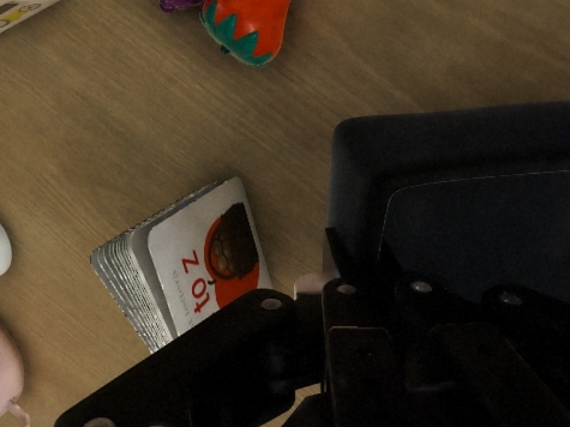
If you measured from the camera, would pixel (305, 179) or pixel (409, 320) be closer? Answer: Of pixel (305, 179) and pixel (409, 320), the camera is closer to pixel (409, 320).
distance camera pixel (394, 340)
In centimetres, please. Answer: From the look of it, pixel (394, 340) is 13.3 cm from the camera.
distance from camera to pixel (514, 77), in centimetres? Answer: From where the picture was taken, pixel (514, 77) is about 25.5 cm away.
camera to pixel (135, 18) distance pls
In centimetres, please. Answer: Looking through the camera, pixel (135, 18) is about 31.9 cm away.
